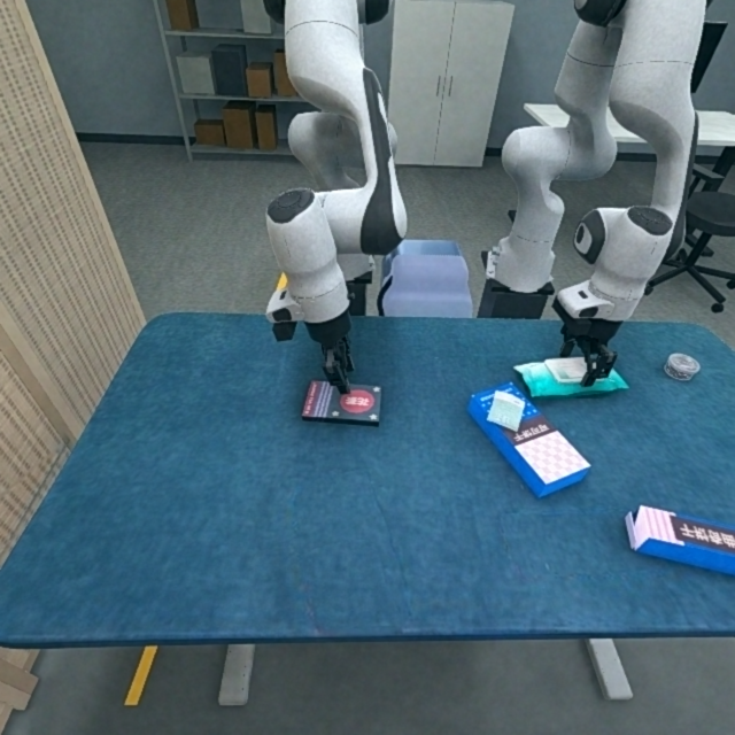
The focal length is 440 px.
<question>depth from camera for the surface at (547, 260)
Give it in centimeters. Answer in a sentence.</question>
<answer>Relative to the camera, the surface at (547, 260) sits at a depth of 116.5 cm.</answer>
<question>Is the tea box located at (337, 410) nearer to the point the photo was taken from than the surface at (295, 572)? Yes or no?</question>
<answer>no</answer>
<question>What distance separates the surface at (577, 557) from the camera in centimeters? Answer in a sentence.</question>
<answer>From where the picture was taken, the surface at (577, 557) is about 66.9 cm away.</answer>
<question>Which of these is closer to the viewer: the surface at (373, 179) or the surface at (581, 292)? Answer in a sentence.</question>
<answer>The nearer to the camera, of the surface at (373, 179) and the surface at (581, 292), is the surface at (373, 179).</answer>
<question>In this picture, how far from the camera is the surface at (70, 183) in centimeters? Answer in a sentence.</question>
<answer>The distance between the lens and the surface at (70, 183) is 117.5 cm.</answer>
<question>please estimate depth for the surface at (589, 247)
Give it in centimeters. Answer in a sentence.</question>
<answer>In camera coordinates, the surface at (589, 247) has a depth of 77.5 cm.</answer>
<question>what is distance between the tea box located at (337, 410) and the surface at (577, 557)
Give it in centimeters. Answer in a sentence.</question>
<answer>Between the tea box located at (337, 410) and the surface at (577, 557), the distance is 46.5 cm.</answer>
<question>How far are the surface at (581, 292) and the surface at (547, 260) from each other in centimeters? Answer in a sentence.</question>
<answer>The segment joining the surface at (581, 292) and the surface at (547, 260) has a length of 41.4 cm.</answer>
